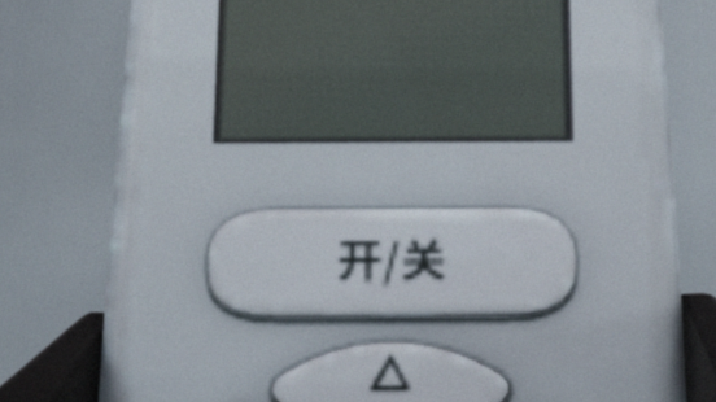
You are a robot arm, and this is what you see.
(1) 17cm — is the spot at pixel (642, 99) closer than that to the camera?
Solution: Yes
(2) Need depth of the spot at pixel (214, 261) from the camera. Answer in a sentence.
Solution: I'd estimate 10.3cm.
(3) I'd like the distance from the camera to the spot at pixel (261, 175). Tell me briefly.
Solution: Around 10.5cm.
(4) Camera-to-spot at pixel (445, 282) range? Tell me briefly.
Solution: Around 10.1cm.
(5) How far from the camera would you say the spot at pixel (187, 178) is? Answer in a sentence.
Solution: The depth is 10.6cm.
